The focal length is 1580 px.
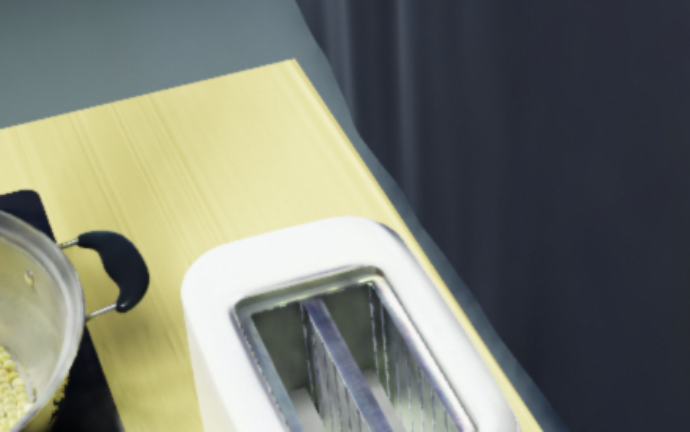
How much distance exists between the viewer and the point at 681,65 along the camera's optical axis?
1.409m

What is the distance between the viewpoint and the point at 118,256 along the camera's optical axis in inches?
38.01

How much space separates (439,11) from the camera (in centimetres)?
187.8

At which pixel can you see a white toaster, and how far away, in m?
(318, 420), 0.894 m

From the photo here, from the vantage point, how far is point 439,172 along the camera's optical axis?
2022mm

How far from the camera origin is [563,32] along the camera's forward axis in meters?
1.598

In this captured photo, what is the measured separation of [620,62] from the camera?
1510 millimetres

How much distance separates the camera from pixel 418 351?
83.0 cm

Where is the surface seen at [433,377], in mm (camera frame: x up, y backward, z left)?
(-83, -812, -45)

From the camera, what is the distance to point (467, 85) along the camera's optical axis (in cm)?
185.6

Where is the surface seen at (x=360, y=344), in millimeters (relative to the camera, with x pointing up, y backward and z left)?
(-74, -914, -9)
